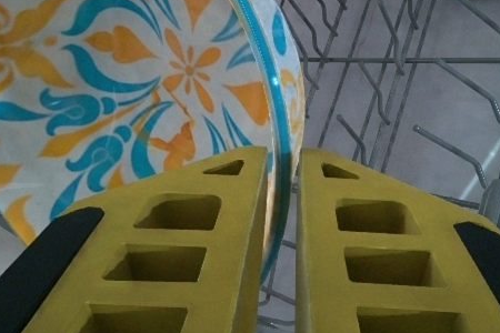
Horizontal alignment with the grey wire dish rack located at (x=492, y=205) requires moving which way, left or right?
right
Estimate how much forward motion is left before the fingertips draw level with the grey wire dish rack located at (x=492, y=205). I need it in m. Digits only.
0.013
